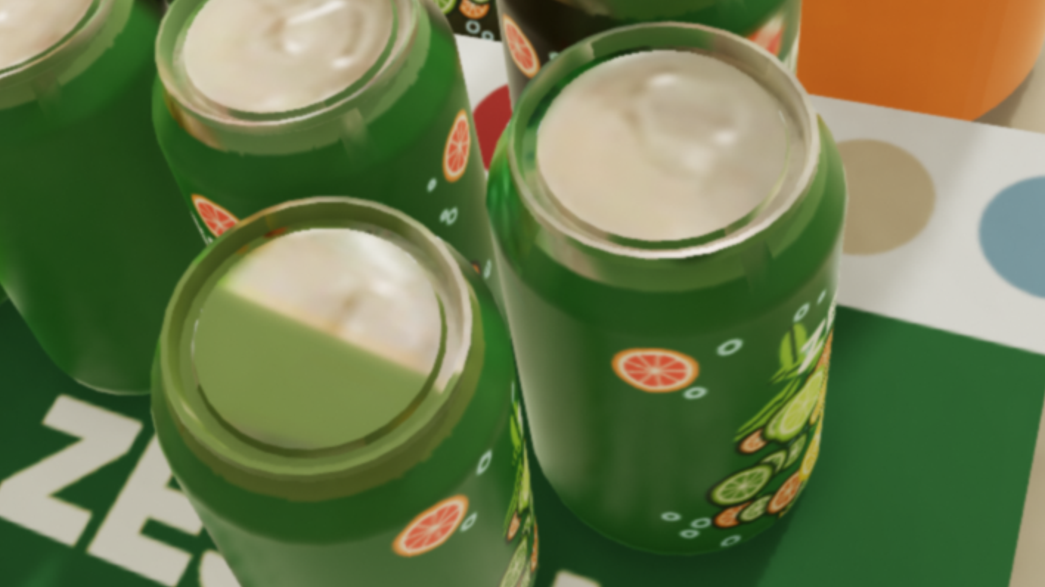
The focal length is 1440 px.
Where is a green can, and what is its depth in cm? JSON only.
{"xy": [372, 356], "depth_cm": 24.5}
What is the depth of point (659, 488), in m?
0.292
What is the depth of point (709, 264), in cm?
24.1
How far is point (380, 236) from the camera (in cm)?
26.2
